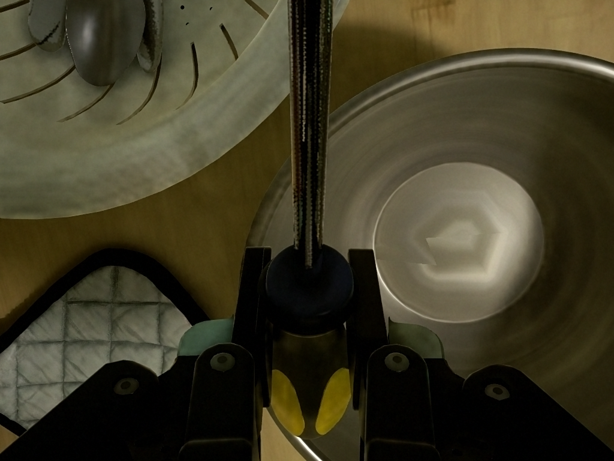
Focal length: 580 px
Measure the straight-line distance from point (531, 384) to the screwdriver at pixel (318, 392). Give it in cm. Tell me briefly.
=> Point (531, 384) and the screwdriver at pixel (318, 392) sit about 6.5 centimetres from each other.
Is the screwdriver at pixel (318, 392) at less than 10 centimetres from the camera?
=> nope
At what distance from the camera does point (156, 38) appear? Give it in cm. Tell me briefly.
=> Seen from the camera, point (156, 38) lies at a depth of 29.8 centimetres.
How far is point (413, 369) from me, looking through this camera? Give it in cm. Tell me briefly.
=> Relative to the camera, point (413, 369) sits at a depth of 11.1 centimetres.
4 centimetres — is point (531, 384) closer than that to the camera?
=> nope
